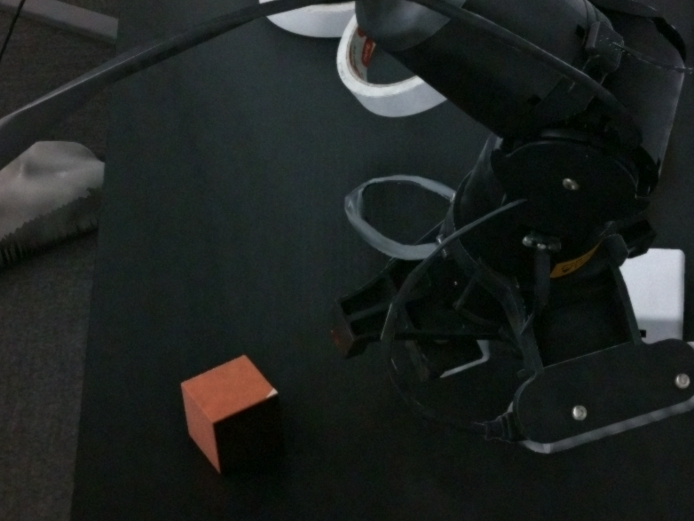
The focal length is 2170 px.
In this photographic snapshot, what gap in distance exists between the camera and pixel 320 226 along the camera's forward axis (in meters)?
1.15

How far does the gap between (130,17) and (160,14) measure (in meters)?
0.02

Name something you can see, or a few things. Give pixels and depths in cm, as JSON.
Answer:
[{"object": "orange-red cube", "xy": [220, 406], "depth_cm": 99.8}]

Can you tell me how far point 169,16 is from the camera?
51.43 inches

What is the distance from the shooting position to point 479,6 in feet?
2.37

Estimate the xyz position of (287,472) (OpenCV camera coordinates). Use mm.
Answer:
(-28, 99, 1011)

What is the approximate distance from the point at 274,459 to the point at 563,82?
334mm

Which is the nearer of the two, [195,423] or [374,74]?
[195,423]

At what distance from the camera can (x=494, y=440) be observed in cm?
101.8

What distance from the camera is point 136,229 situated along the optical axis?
45.45 inches

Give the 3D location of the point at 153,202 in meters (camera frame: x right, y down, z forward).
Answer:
(-0.105, -0.031, 1.171)

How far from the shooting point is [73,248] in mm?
2294

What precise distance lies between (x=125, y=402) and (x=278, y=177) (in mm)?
184

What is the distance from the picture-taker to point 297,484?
1.00 metres

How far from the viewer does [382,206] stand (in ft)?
3.79

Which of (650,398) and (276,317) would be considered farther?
(276,317)

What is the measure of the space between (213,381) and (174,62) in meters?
0.31

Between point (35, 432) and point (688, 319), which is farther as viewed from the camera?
point (35, 432)
